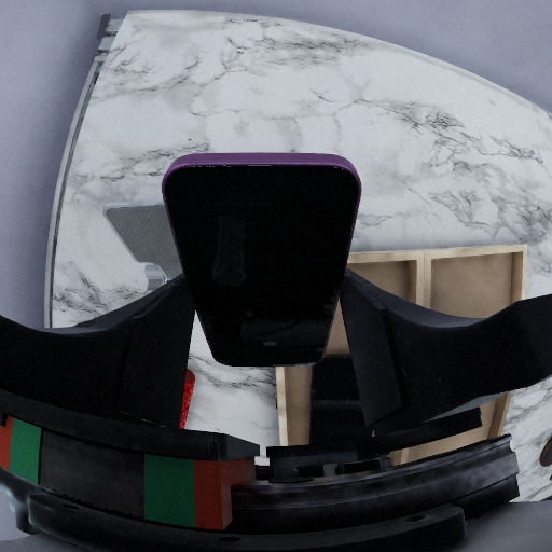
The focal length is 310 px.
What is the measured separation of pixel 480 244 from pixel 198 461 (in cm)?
36.5

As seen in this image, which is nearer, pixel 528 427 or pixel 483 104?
pixel 483 104

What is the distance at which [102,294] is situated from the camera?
30.5 cm

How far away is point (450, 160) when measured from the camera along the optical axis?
0.939ft

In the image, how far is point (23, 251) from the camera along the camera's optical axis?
0.293 metres

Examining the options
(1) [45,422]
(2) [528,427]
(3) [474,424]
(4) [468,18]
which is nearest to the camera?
(1) [45,422]

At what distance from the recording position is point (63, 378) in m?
0.056

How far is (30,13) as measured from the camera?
0.164 meters

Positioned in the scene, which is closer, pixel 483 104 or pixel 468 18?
pixel 468 18

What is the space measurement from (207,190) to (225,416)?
0.960 feet

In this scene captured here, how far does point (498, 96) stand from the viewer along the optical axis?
0.273m

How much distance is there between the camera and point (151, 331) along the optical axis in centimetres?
9.9

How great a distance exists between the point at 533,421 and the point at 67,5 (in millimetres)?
861

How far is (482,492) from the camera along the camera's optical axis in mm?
27

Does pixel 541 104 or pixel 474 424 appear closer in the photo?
pixel 474 424

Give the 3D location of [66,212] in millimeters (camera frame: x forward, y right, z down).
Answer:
(293, -239, -61)

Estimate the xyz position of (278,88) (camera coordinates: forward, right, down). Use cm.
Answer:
(27.6, 0.0, -18.9)

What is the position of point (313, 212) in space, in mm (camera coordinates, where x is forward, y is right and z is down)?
(109, 13, -22)

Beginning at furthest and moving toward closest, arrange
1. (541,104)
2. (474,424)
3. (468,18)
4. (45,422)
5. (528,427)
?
(528,427) > (541,104) > (468,18) > (474,424) > (45,422)

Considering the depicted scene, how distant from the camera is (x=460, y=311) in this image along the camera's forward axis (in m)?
0.303

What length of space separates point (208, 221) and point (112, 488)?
97 mm

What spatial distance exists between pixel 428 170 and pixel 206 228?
27.2cm

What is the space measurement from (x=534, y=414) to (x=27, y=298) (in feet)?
2.418
